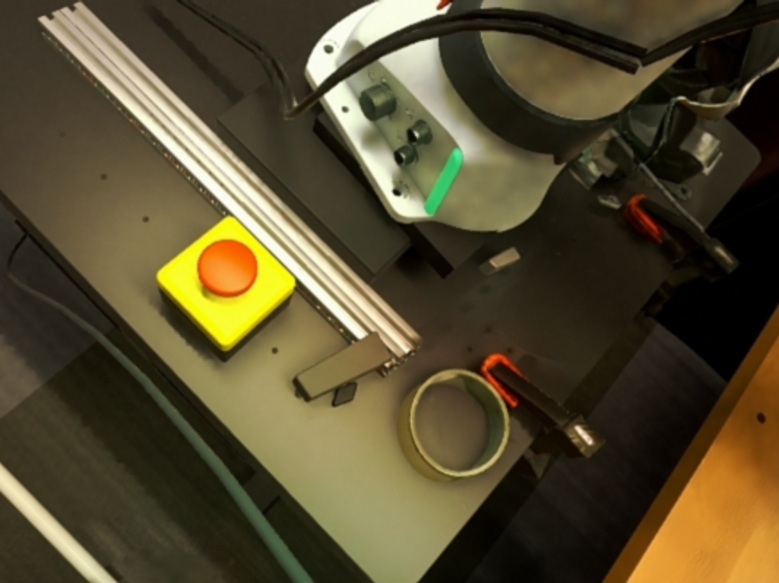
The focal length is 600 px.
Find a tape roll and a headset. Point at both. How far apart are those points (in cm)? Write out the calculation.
Tape roll: at (496, 402), depth ≈ 48.1 cm
Headset: at (766, 51), depth ≈ 50.4 cm
Offset in the image plane ≈ 37.4 cm
Depth offset = 50.4 − 48.1 = 2.3 cm
Total distance = √(offset in the image plane² + depth offset²) = √(37.4² + 2.3²) = 37.5 cm
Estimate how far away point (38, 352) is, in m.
1.220
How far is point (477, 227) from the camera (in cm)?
46.9
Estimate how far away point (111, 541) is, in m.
1.148
